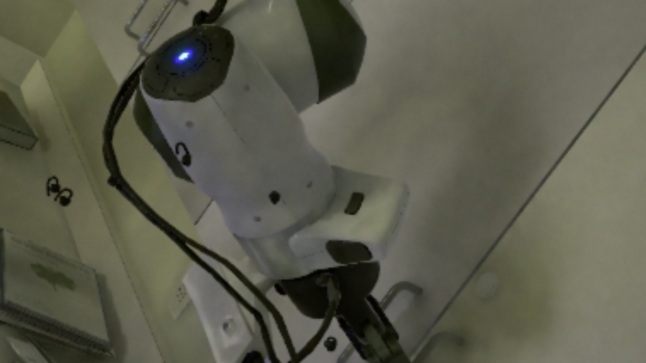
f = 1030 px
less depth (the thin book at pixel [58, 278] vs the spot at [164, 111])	the spot at [164, 111]
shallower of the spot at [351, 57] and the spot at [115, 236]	the spot at [351, 57]
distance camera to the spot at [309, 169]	72 cm
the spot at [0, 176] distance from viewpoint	236 cm
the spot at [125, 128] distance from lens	239 cm
